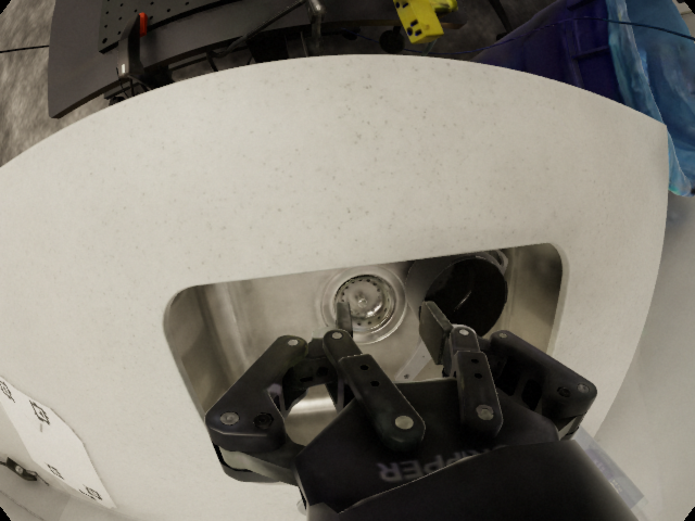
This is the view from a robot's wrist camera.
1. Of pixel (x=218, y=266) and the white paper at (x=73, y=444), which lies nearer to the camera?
Pixel (x=218, y=266) is closer to the camera.
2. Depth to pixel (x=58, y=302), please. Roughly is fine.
Maybe 18 centimeters.
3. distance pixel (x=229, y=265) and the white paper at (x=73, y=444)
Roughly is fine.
It comes to 42 centimeters.
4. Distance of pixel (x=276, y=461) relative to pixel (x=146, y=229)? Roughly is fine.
Straight line: 19 centimeters.
